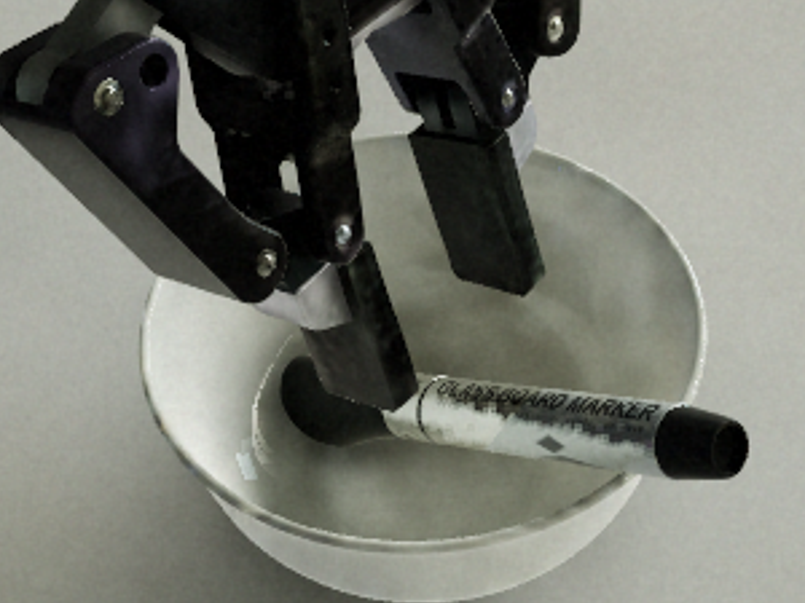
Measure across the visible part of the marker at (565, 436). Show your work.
Actual size ≈ 1.5 cm
Endpoints: (562, 463), (571, 391)
Size in the image = √((571 - 562)² + (463 - 391)²) = 73 px
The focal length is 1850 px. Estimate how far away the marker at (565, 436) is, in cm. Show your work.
Depth = focal length · actual size / size in the image = 1850 · 1.5 / 73 = 38.0 cm
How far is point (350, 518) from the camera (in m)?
0.441
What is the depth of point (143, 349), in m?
0.411
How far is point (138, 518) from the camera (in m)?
0.462
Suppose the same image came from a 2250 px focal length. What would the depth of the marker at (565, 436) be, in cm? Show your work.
Depth = focal length · actual size / size in the image = 2250 · 1.5 / 73 = 46.2 cm
